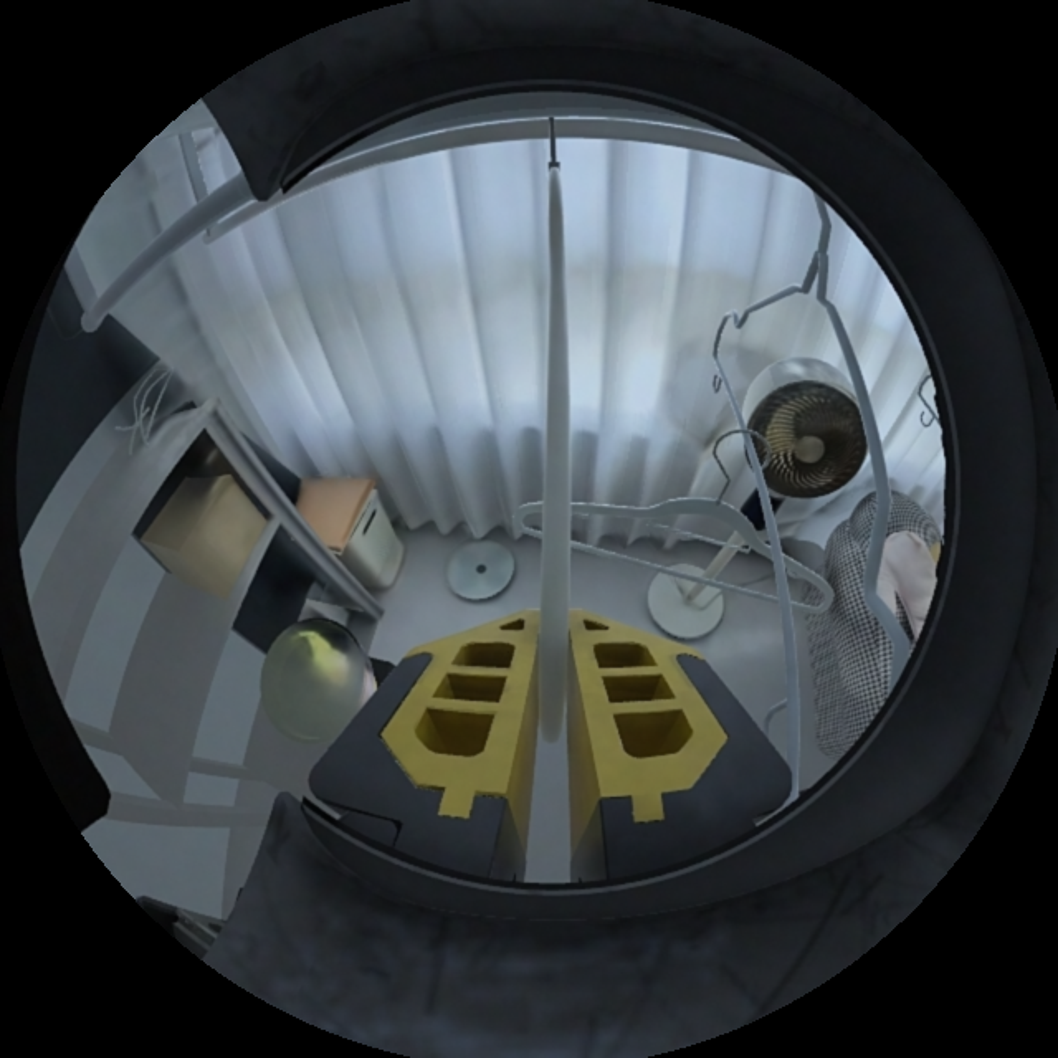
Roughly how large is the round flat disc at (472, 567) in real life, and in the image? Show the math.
Real size ≈ 29.7 cm
Edges: (443, 567), (514, 567)
Size in the image = 514 − 443 = 71 px
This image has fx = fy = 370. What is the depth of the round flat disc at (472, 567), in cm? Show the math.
Depth = focal length × real size ÷ size in the image = 370 × 29.7 ÷ 71 = 154.8 cm
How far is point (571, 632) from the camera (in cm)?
7.9
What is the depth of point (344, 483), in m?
1.363
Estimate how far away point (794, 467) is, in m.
0.568
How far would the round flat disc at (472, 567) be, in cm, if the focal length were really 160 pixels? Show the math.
Depth = focal length × real size ÷ size in the image = 160 × 29.7 ÷ 71 = 66.9 cm
